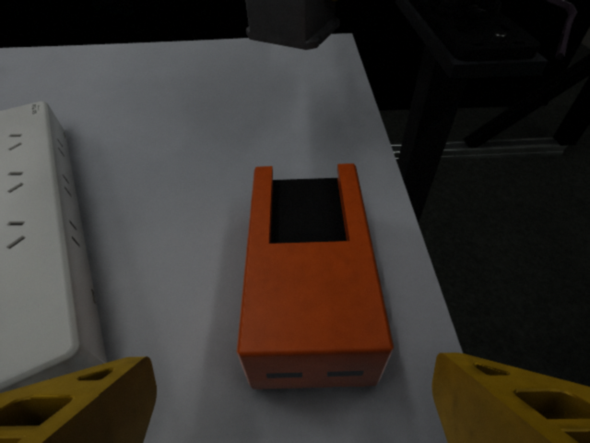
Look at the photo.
I want to know how far the point at (379,353) is from the camera.
Around 4.5 inches.
Could you estimate how far the orange box near (292,261) is from the camera?
Around 5.4 inches.
Depth of the point at (481,242) from the viewer?
Around 38.1 inches.
How far into the scene is the point at (303,46), counting from the camera?
Around 6.6 inches.
So how much further back is the point at (526,84) than the point at (85,125), then?
Around 42.1 inches.
Which would the camera see as farther away: the point at (340,378) or the point at (501,161)?
The point at (501,161).
How far is the orange box near (292,261) located from the point at (303,46)?
Around 4.1 inches.
